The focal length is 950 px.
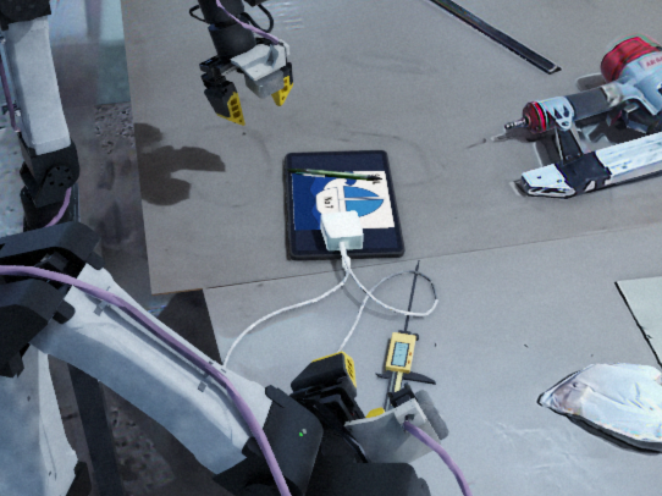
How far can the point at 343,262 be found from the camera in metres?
1.310

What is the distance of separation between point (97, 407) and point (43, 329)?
0.989m

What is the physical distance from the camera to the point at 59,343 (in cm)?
66.5

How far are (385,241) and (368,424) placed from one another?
546 mm

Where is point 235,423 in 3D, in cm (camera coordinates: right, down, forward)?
(-7.1, 13.0, 69.8)

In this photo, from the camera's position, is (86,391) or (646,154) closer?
(646,154)

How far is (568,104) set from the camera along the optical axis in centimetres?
152.5

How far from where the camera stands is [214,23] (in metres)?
1.290

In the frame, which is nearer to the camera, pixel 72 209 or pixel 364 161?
pixel 72 209

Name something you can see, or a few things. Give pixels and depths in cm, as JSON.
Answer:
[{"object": "long black strip", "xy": [533, 56], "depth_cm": 174.6}, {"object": "nail gun", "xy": [628, 89], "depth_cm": 155.0}, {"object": "white charger adapter", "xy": [348, 220], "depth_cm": 133.7}, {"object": "black tablet", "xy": [308, 222], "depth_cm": 137.0}, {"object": "white plastic bag", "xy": [623, 403], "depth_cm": 109.4}, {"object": "yellow digital caliper", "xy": [400, 361], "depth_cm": 116.9}]

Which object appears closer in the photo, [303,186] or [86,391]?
[303,186]

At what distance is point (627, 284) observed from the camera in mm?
1290

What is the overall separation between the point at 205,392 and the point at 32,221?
2.363 ft

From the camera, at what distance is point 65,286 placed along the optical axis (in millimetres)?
661

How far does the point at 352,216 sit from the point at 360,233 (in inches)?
1.53

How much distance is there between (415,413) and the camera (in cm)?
79.6

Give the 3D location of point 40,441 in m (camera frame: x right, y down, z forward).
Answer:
(-0.243, 0.162, 0.785)

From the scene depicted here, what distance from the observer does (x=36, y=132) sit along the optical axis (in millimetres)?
1231
